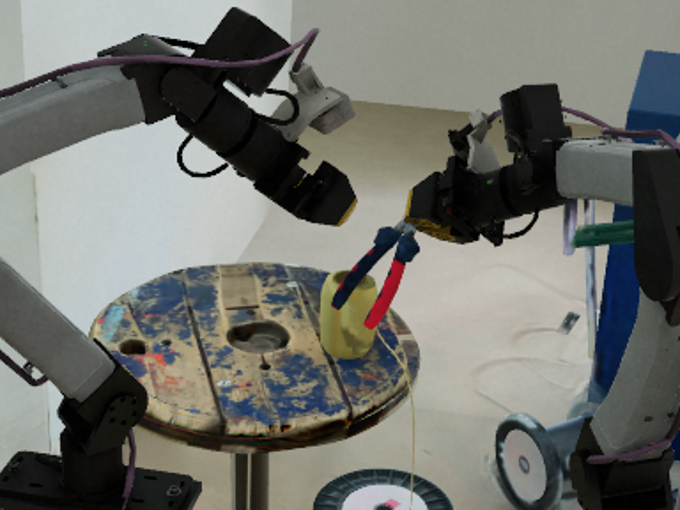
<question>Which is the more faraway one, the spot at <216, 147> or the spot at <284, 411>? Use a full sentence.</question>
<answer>Depth comparison of the spot at <216, 147> and the spot at <284, 411>: the farther is the spot at <284, 411>.</answer>
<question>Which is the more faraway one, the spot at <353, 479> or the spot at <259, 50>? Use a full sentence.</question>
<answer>Depth comparison of the spot at <353, 479> and the spot at <259, 50>: the farther is the spot at <353, 479>.</answer>
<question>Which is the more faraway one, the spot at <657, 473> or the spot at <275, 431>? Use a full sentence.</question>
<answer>Depth comparison of the spot at <657, 473> and the spot at <275, 431>: the farther is the spot at <275, 431>.</answer>
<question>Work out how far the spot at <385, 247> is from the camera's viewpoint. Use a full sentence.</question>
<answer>Seen from the camera, the spot at <385, 247> lies at a depth of 1.43 m.</answer>
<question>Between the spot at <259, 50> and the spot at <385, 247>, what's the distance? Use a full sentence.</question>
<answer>Going straight from the spot at <259, 50> to the spot at <385, 247> covers 0.33 m.</answer>
